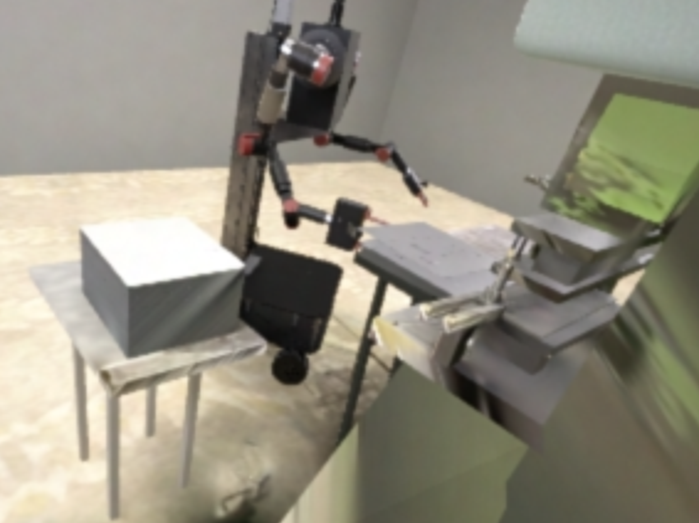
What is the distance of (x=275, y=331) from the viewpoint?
1945 millimetres

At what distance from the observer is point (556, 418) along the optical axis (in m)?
0.799

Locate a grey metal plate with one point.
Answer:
[403, 238]

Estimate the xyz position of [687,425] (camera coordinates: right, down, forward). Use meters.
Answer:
(0.405, 0.224, 0.695)

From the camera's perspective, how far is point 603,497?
2.523 feet

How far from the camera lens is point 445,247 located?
1.310 metres

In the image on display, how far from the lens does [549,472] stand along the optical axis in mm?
817

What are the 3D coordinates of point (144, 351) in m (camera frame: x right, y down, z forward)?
(-0.442, 0.193, 0.883)

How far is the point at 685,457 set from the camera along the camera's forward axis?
701 mm

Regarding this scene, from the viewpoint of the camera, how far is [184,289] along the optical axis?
0.894 m

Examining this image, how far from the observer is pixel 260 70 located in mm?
1718

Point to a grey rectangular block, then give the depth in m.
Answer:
(156,324), 0.879 m
